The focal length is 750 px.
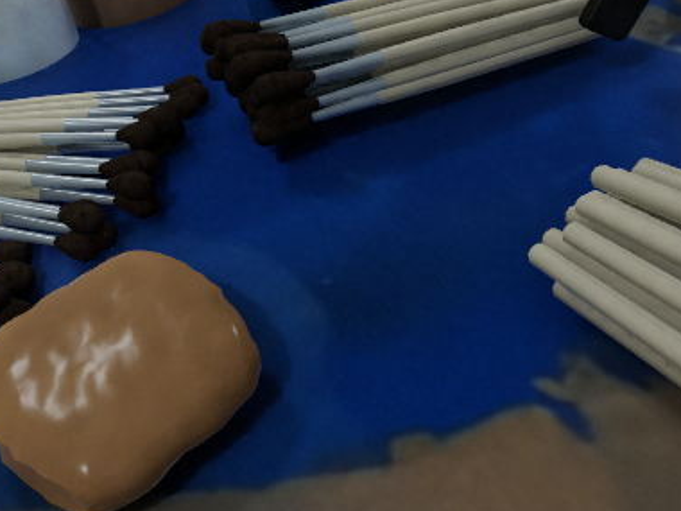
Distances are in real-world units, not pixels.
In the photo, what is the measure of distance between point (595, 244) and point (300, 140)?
154 mm

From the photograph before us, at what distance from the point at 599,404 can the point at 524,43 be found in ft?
0.557

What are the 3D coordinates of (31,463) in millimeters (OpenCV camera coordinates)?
(-77, 51, 187)

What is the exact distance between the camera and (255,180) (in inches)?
11.99

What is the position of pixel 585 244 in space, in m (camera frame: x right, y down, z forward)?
(0.062, -0.004, 0.203)

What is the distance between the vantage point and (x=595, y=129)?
0.297m

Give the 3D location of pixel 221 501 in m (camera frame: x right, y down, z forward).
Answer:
(-0.031, 0.062, 0.197)

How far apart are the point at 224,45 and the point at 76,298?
13.3 centimetres

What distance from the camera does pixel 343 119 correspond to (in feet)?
1.086

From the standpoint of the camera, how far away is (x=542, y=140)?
0.973 feet

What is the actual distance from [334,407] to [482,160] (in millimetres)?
124

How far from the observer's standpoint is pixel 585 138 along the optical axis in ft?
0.963

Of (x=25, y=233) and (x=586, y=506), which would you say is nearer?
(x=586, y=506)

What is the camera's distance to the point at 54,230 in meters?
0.289

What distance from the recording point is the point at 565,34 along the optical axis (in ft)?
1.064

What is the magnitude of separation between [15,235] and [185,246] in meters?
0.071

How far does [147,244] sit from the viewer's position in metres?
0.282

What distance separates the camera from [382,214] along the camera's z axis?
0.276 meters

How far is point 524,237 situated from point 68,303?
0.147 meters
